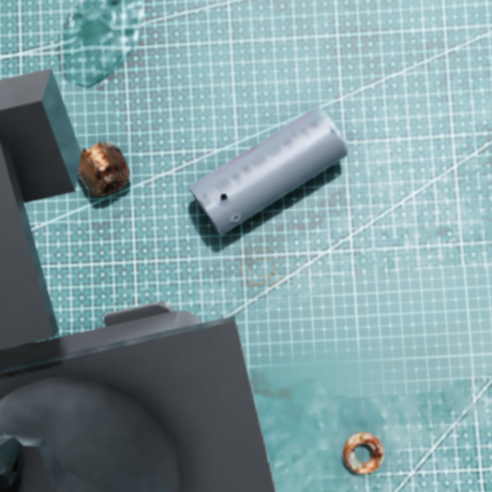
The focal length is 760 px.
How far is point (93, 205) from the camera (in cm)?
35.1
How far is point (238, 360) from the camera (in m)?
0.196
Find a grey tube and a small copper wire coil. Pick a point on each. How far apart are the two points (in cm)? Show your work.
Grey tube: pixel (297, 153), depth: about 32.3 cm
Small copper wire coil: pixel (375, 446), depth: about 32.7 cm
Offset in the image plane: about 13.0 cm
Depth offset = 32.7 - 32.3 = 0.4 cm
Distance = sqrt(offset in the image plane^2 + depth offset^2) = sqrt(13.0^2 + 0.4^2) = 13.0 cm
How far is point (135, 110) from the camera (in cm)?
35.4
